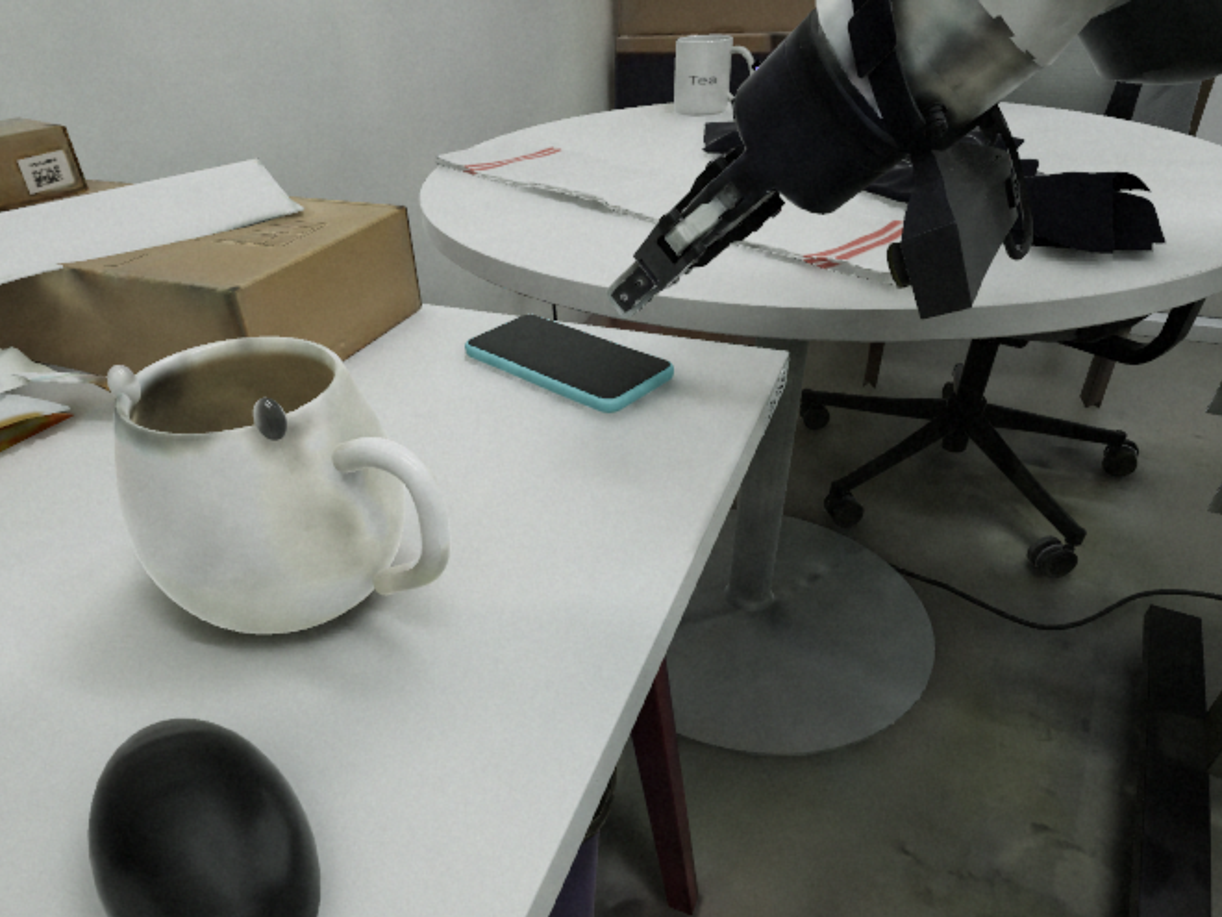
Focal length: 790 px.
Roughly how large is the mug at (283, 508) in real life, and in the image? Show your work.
Real span: about 12.8 cm
Endpoints: (243, 337), (311, 625)
Apparent span = sqrt((311 - 243)^2 + (625 - 337)^2) = 296 px
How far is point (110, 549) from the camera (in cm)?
39.6
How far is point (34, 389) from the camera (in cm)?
55.2
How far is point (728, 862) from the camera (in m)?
1.026
